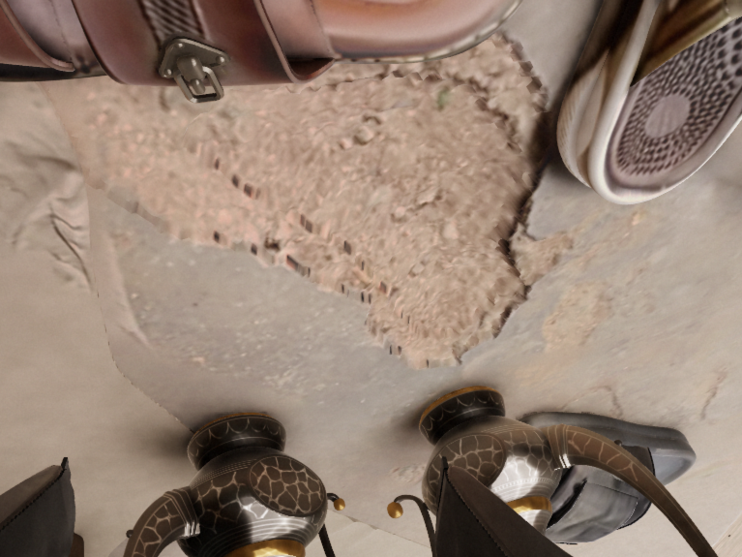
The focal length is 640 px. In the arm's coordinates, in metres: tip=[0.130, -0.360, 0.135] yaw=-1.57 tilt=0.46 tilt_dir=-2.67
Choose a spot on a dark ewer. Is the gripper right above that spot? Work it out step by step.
Dark ewer: pixel (462, 413)
Spot straight below the gripper: (169, 68)
Gap right in the image ≈ 0.189 m
Gap up in the image ≈ -0.309 m
Image right, in the arm's axes = (cos(yaw), sin(yaw)) = (cos(-1.57), sin(-1.57)) = (0.001, -1.000)
Image up, in the arm's axes = (-sin(yaw), cos(yaw)) = (1.000, 0.001)
Move = gap right × image right + gap up × image up = 0.189 × (0.001, -1.000) + (-0.309) × (1.000, 0.001) = (-0.309, -0.189) m
Target = tip + move = (0.130, -0.360) + (-0.309, -0.189) = (-0.179, -0.549) m
Distance to move = √((-0.309)² + (-0.189)²) = 0.362 m
Lined up (within 0.02 m)? 0.362 ≥ 0.02, so no
